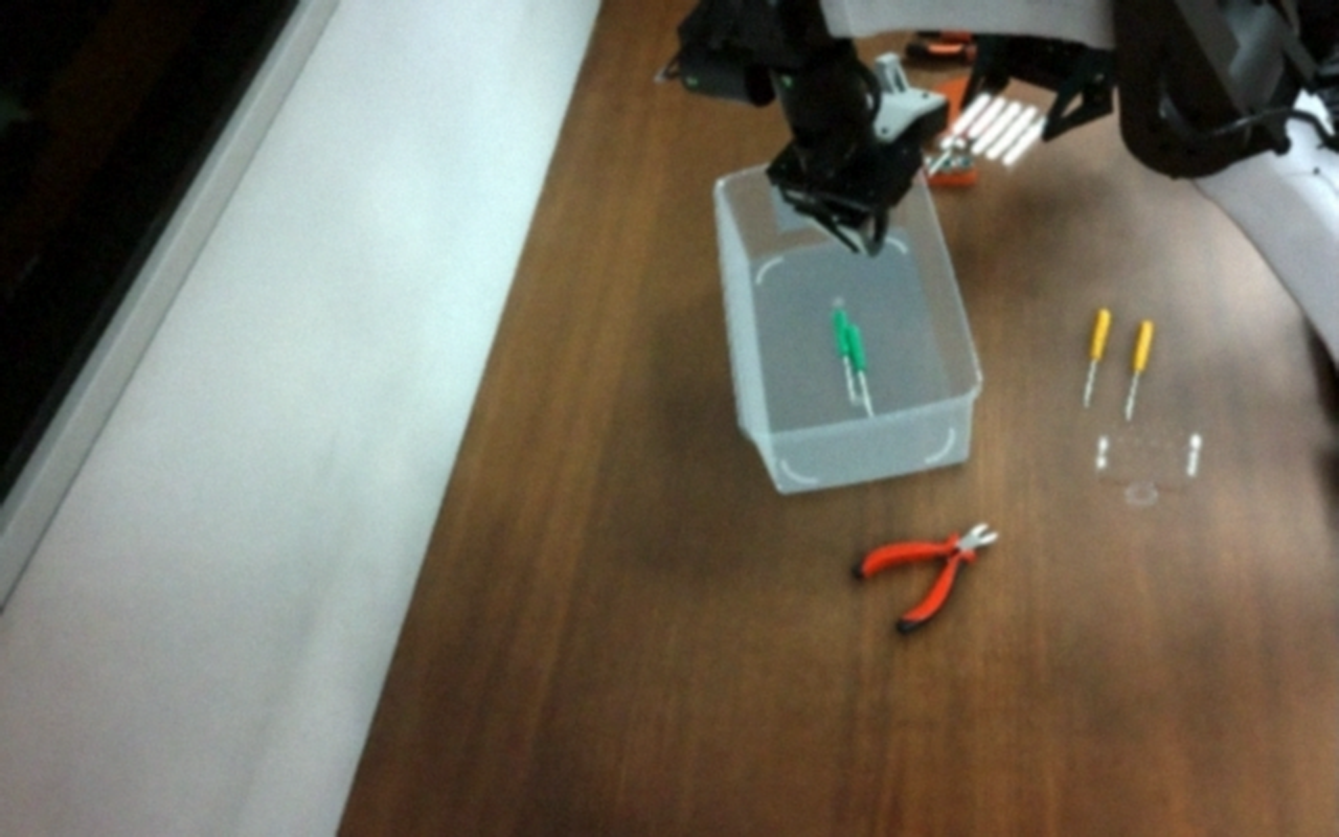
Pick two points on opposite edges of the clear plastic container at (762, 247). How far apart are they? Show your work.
Actual span ~ 18.9 cm
Edges: (728, 335), (962, 303)
Span in pixels = sqrt((962 - 728)**2 + (335 - 303)**2) = 236 px
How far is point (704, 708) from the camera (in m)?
0.817
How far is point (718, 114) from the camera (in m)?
1.247
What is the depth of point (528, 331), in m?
1.109
